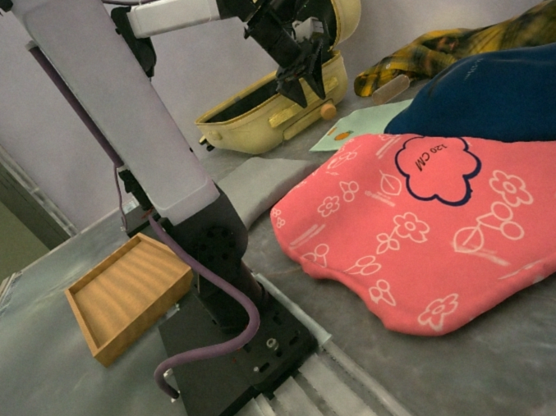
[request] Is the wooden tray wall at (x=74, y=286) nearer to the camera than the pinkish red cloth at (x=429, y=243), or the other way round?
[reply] pinkish red cloth
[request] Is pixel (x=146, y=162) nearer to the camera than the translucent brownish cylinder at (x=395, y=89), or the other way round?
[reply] pixel (x=146, y=162)
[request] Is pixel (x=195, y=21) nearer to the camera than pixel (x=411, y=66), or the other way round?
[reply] pixel (x=195, y=21)
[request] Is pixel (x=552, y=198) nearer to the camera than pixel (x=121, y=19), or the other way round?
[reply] pixel (x=552, y=198)
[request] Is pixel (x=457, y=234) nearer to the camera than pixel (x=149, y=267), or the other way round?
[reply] pixel (x=457, y=234)
